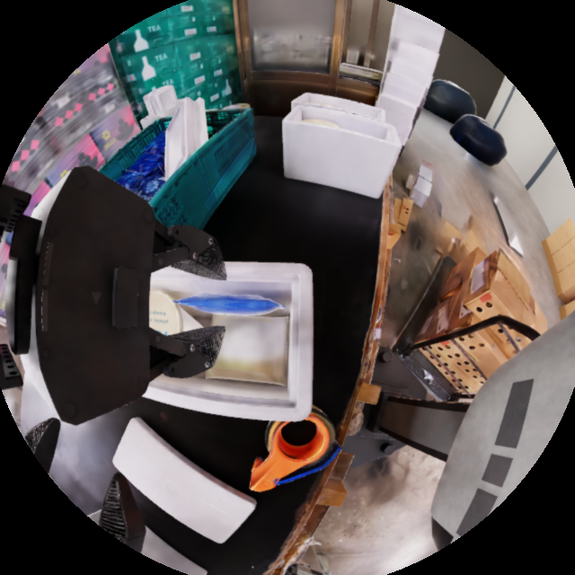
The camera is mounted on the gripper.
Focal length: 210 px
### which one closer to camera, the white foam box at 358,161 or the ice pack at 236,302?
ice pack

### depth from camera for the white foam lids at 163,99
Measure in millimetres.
503

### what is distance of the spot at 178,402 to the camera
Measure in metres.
0.162

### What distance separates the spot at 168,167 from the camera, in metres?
0.450

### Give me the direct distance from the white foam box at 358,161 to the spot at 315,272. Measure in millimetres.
297

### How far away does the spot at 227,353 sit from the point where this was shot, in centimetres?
24.7

